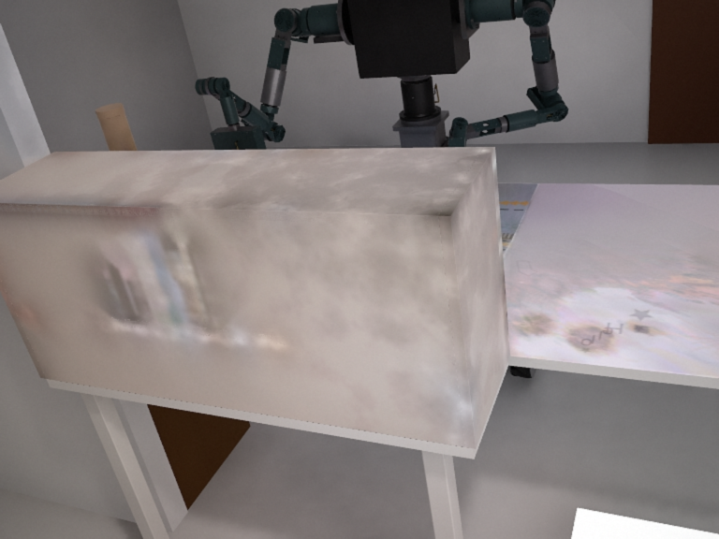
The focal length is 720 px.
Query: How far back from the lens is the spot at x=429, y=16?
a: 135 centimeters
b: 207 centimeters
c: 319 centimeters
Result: b
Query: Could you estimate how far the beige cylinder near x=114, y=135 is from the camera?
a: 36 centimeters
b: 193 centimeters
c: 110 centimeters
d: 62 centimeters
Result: b
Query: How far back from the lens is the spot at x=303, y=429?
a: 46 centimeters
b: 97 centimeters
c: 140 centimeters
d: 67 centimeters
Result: c
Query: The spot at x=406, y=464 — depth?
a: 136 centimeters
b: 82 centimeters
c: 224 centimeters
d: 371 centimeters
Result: c
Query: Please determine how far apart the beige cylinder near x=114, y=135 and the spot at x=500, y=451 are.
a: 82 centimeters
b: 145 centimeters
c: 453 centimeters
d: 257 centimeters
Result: b
